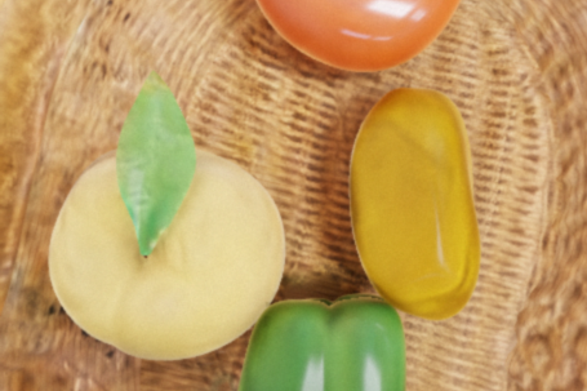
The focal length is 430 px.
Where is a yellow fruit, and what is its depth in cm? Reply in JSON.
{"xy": [173, 243], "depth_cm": 13.5}
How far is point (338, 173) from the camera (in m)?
0.198
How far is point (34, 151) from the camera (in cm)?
15.7
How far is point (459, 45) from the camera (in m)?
0.201
